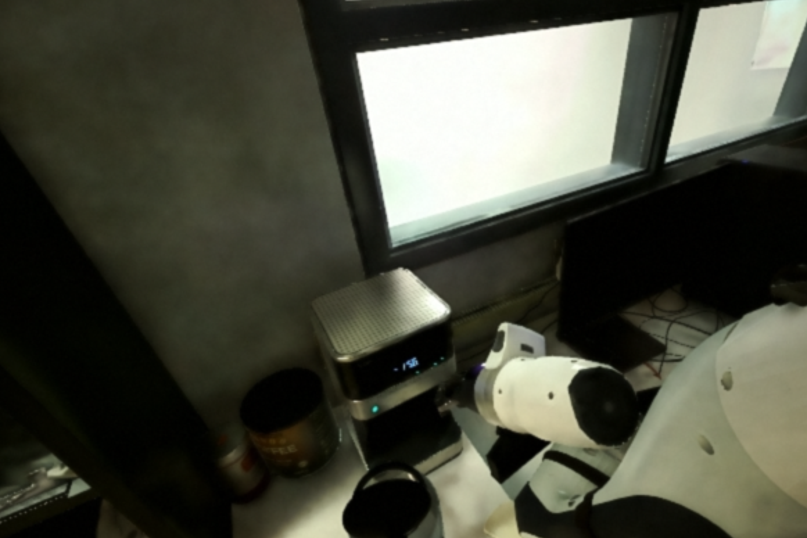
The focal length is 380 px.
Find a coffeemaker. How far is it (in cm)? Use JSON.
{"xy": [384, 383], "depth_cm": 59.2}
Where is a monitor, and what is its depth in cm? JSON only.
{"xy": [635, 235], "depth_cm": 92.1}
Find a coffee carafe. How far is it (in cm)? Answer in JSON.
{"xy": [404, 515], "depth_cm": 49.9}
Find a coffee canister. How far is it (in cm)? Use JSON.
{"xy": [300, 444], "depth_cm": 73.8}
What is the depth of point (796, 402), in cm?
15.4
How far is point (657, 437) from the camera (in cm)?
23.2
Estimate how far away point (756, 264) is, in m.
1.141
